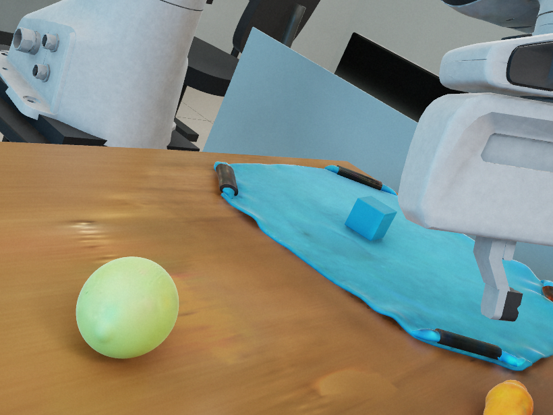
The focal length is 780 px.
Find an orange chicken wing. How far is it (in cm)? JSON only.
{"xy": [505, 413], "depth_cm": 44.4}
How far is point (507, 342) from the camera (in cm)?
58.6
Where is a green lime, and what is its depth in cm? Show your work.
Position in the image: (107, 310)
Edge pixels: (76, 307), (178, 307)
Apparent span = 178 − 76 = 102 px
True span ≈ 4.7 cm
Distance from the camera = focal length × true span ÷ apparent span = 780 × 4.7 ÷ 102 = 35.9 cm
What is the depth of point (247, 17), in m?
2.187
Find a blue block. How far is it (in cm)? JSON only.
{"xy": [365, 214], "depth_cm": 66.3}
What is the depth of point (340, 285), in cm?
55.6
